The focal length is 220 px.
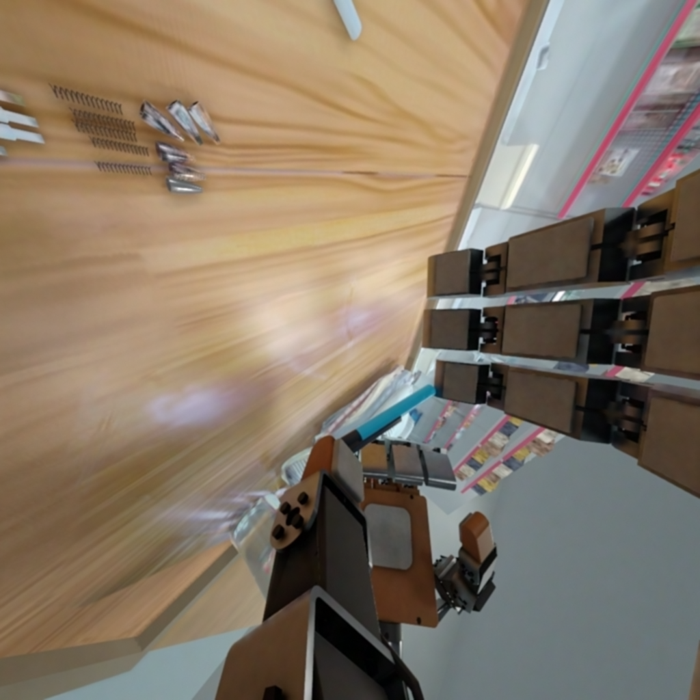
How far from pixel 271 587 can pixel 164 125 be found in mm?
208

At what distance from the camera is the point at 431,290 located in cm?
15.6

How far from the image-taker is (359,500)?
101 millimetres

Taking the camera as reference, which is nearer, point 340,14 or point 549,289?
point 549,289

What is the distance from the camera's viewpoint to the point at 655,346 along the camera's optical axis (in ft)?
0.267

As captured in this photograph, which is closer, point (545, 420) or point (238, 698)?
point (238, 698)

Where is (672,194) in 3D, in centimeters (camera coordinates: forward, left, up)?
(8.2, -11.9, 5.7)

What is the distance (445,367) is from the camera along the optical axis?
0.161 m

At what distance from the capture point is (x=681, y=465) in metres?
0.073

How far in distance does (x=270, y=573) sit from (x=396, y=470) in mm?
303

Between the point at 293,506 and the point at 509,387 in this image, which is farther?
the point at 509,387

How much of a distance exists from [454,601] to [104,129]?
1.570 ft

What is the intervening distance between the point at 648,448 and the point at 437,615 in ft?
1.076

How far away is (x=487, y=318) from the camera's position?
0.487 feet

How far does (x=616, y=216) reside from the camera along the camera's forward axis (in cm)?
9.5

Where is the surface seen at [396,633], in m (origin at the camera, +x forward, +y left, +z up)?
(0.239, -0.050, -0.306)

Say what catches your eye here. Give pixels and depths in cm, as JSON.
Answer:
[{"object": "white cylinder", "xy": [345, 5], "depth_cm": 14.7}, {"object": "teal cylinder", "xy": [379, 422], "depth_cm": 13.9}, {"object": "crumpled whitish sheet", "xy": [368, 403], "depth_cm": 49.9}]

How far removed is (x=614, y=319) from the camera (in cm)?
10.3
